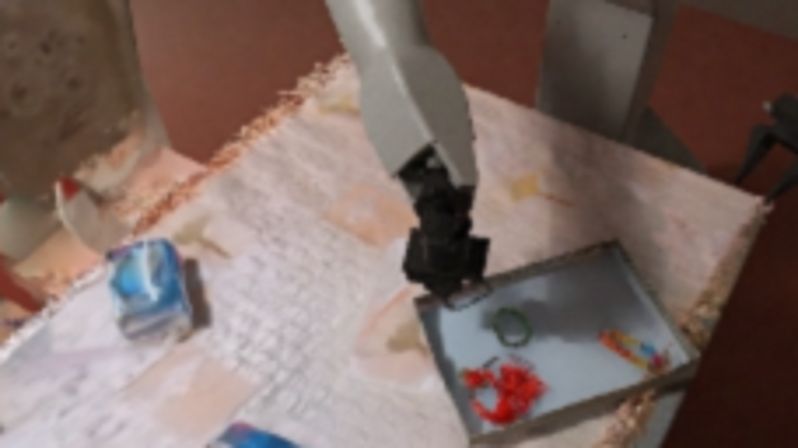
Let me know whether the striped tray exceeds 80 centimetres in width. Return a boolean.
False
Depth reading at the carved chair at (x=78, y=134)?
Around 150.8 centimetres.
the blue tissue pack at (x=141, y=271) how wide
Looks like 9.7 centimetres.
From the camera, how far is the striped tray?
Approximately 110.1 centimetres.
